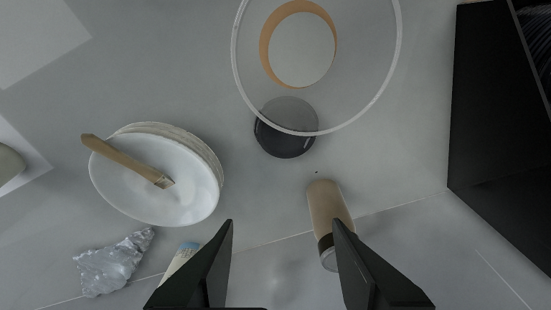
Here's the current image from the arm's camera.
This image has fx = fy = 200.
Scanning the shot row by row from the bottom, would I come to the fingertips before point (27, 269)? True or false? false
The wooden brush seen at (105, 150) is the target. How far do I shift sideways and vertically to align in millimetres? left by 196 millimeters / up by 60 millimeters
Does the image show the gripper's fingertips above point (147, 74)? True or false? false
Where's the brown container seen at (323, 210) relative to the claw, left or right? right
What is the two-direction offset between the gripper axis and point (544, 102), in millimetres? right by 215 millimeters / up by 111 millimeters
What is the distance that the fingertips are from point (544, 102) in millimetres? 243 millimeters
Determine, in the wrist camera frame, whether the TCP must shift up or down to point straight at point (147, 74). up
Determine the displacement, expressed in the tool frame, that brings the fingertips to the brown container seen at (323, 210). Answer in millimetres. right by 60 millimeters / down by 32 millimeters / forward by 92 millimeters
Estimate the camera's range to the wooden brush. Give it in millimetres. 218 millimeters
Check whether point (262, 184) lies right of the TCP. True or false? false
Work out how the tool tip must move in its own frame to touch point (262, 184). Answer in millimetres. left by 30 millimeters / down by 21 millimeters / forward by 158 millimeters
